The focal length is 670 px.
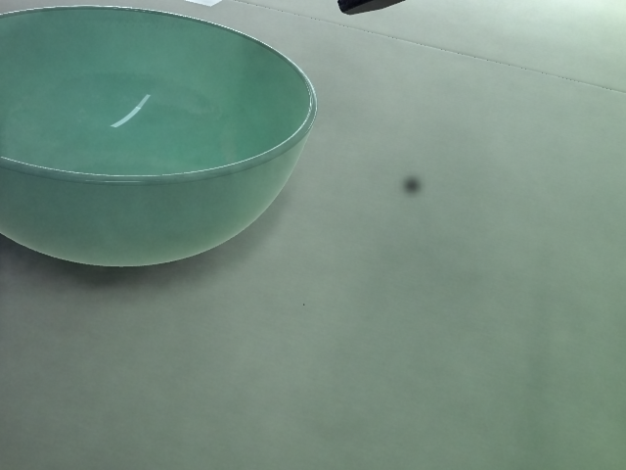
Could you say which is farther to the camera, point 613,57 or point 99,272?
point 613,57

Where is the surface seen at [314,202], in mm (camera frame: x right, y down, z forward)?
(1, -14, 291)

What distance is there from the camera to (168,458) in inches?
7.09

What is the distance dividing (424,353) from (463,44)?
0.322 meters

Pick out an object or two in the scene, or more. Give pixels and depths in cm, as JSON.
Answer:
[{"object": "green bowl", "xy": [79, 128], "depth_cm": 28.2}]

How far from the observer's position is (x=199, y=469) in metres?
0.179

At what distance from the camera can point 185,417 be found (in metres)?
0.191

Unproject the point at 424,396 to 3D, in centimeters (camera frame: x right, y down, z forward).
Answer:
(3.5, 5.1, 21.2)

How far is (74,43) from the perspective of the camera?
0.276 meters

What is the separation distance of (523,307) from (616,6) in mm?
508

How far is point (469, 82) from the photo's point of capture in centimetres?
42.9

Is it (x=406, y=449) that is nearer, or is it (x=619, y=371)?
(x=406, y=449)

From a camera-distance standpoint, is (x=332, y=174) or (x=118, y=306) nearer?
(x=118, y=306)

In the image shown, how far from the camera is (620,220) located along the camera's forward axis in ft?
1.047

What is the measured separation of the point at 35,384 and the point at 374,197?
16.4cm

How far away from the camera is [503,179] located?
0.333 metres

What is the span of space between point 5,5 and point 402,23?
27.1 cm

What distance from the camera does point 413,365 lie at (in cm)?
22.2
